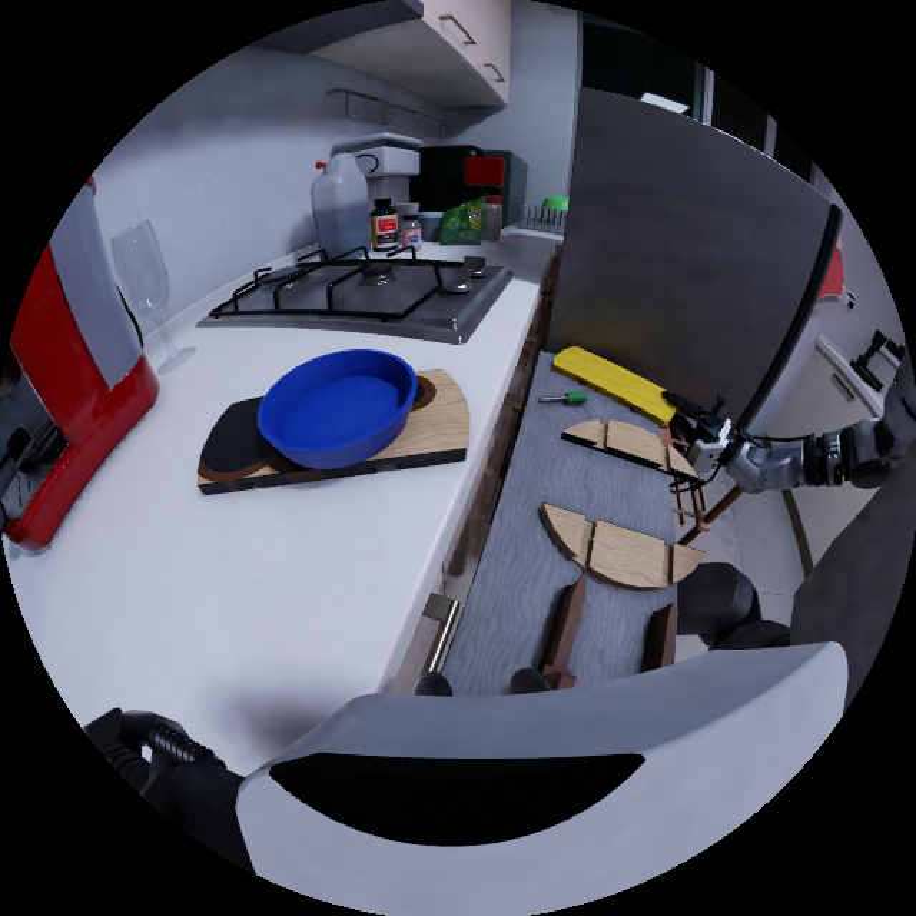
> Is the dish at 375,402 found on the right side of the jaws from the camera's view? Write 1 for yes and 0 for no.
0
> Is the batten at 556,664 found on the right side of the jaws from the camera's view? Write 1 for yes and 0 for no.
1
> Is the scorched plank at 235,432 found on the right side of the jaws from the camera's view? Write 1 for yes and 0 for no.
0
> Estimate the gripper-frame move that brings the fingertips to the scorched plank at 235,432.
6.8 inches to the left; 4.2 inches up; 3.6 inches forward
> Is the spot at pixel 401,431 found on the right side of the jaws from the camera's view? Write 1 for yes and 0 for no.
0
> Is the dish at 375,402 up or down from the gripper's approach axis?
up
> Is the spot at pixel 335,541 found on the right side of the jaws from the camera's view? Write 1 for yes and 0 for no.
0
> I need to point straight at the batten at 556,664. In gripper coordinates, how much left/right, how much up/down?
2.2 inches to the right; 1.9 inches down
